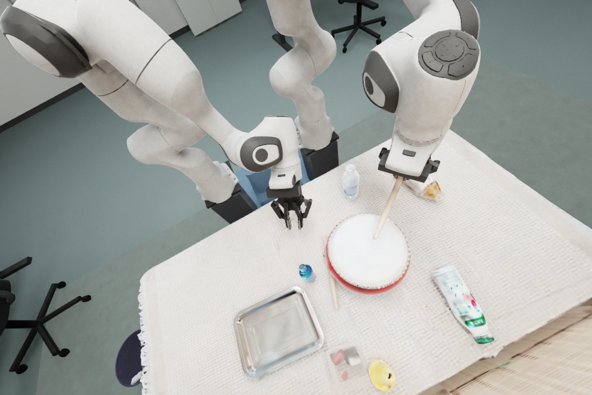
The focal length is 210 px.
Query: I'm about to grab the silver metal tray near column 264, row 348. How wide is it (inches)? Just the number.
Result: 10.2
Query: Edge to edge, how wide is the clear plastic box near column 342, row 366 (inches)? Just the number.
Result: 3.2
